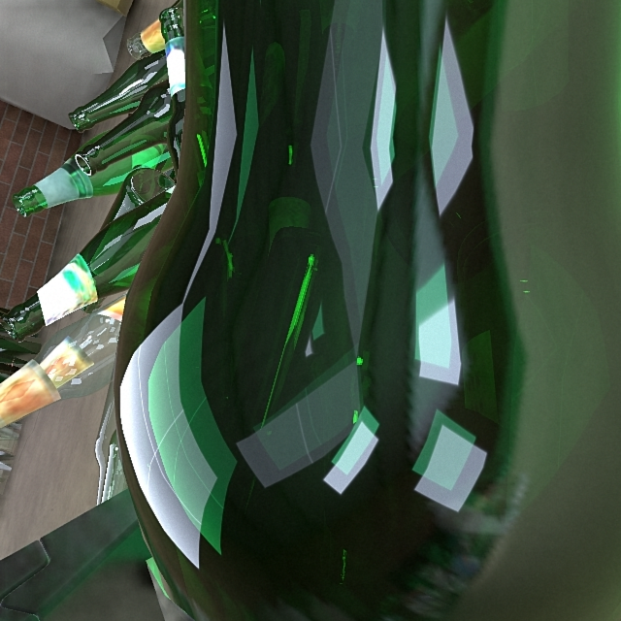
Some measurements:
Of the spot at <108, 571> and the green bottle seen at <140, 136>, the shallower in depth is the spot at <108, 571>.
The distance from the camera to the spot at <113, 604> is 2.7 inches.
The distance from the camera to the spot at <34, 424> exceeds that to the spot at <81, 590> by 65.2 inches.
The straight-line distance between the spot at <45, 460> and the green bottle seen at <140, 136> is 41.4 inches.
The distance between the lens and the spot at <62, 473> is 45.7 inches.
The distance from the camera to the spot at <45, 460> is 54.5 inches.
